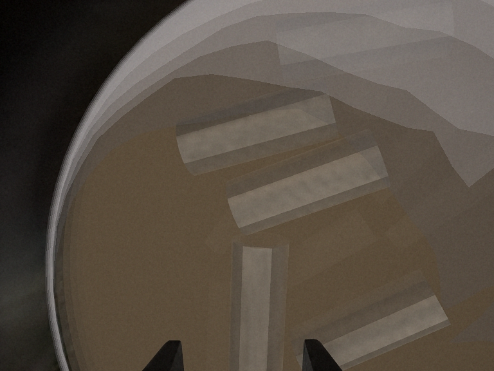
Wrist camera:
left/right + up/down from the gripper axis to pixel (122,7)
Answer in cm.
The gripper should go 2.7 centimetres to the left and 7.2 centimetres up.
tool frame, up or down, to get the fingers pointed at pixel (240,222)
To aim directly at pixel (240,222), the end effector must shift, in its own frame, up.
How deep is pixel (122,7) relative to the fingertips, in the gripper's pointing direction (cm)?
3.2 centimetres forward.
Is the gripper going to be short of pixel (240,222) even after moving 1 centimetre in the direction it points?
yes
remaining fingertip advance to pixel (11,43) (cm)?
1.3 centimetres forward.
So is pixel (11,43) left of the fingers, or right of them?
Pretty sure it's left.
